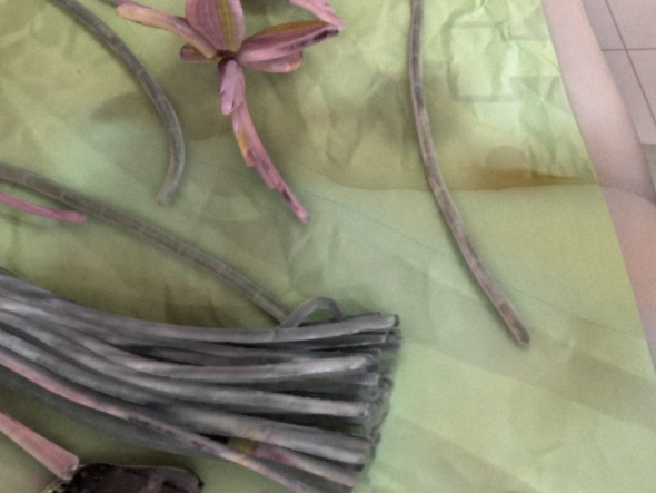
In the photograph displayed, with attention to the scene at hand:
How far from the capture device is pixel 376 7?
1.861 ft

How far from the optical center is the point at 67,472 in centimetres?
39.2

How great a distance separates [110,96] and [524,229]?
0.871ft

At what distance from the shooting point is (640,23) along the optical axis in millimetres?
1263

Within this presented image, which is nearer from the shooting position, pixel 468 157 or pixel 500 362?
pixel 500 362

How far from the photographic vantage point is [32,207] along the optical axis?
18.10 inches

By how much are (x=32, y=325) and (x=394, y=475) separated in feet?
0.593

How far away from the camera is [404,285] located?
45.4cm

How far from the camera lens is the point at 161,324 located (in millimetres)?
395

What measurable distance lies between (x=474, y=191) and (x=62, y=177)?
0.781 ft

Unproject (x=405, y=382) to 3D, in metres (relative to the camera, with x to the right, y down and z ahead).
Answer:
(0.040, 0.069, 0.425)

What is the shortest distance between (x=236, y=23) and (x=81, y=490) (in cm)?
25.0

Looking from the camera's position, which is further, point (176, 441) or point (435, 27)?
point (435, 27)

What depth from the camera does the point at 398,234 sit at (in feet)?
1.544

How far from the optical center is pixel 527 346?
0.436 meters

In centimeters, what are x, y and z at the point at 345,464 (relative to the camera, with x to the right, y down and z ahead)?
(0.9, 10.1, 39.2)

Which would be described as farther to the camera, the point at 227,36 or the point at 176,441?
the point at 227,36

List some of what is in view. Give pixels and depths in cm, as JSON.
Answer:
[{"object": "gray stem", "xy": [172, 126], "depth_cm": 49.4}]
